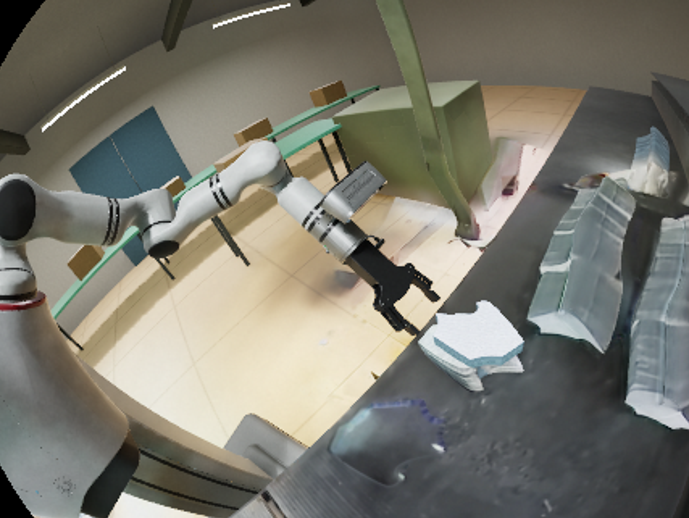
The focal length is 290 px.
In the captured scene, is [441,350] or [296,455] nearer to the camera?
[441,350]

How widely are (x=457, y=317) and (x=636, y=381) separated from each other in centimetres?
30.9

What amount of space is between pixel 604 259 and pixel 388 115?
1794 mm

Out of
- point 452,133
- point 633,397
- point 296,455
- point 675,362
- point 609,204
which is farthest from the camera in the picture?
point 452,133

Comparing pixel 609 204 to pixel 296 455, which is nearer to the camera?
pixel 609 204

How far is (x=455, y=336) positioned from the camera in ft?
1.293

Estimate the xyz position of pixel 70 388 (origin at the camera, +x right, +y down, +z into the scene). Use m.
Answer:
(-0.355, 0.158, 0.222)

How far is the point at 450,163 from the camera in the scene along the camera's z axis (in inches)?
66.10

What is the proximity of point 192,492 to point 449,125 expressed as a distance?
201.6 centimetres

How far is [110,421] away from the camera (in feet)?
0.886

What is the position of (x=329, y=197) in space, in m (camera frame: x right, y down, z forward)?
(-0.017, -0.070, 0.326)

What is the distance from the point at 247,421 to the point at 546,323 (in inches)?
42.07

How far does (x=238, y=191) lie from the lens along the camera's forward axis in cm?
40.2

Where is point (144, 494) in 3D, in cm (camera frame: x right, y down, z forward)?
(-46.2, 51.2, 37.6)

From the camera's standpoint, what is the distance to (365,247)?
0.419 metres

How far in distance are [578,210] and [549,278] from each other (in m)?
0.230

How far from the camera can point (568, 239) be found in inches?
17.40

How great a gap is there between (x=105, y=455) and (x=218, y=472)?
0.414 m

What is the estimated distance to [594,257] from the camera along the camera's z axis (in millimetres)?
345

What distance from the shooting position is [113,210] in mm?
306

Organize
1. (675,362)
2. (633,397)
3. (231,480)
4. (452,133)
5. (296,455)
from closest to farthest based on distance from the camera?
(675,362)
(633,397)
(231,480)
(296,455)
(452,133)

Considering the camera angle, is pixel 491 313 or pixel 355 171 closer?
pixel 355 171

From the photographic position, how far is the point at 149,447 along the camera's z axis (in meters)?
0.414
